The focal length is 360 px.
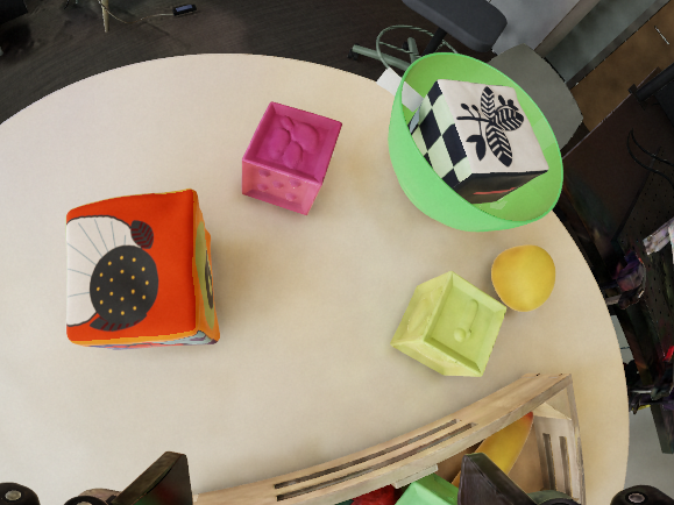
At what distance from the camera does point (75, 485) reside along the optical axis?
0.170 metres

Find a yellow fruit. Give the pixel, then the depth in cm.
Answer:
[533, 278], 25.0 cm

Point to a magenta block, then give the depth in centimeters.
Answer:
(289, 163), 22.2 centimeters

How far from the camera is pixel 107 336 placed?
14.2cm

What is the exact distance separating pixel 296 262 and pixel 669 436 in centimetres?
71.2

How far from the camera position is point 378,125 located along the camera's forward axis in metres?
0.314

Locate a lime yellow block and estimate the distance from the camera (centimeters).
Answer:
[469,321], 22.2 centimeters

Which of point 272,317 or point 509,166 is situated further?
point 272,317

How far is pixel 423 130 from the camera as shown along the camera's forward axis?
0.844 ft

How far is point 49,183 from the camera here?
225 millimetres

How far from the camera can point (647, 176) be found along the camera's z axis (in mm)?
496

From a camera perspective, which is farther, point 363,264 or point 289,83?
point 289,83

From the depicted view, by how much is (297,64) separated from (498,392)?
13.88 inches

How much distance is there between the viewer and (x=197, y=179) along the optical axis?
0.258m

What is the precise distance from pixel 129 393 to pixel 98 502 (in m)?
0.184

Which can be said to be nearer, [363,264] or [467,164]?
[467,164]

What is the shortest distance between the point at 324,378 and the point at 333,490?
83 millimetres

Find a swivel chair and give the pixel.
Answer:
(477, 19)

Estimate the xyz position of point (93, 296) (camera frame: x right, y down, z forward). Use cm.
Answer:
(-11.8, 2.1, 14.4)

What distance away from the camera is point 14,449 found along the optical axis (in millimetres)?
162

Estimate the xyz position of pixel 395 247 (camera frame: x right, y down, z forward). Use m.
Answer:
(0.047, -0.004, 0.283)
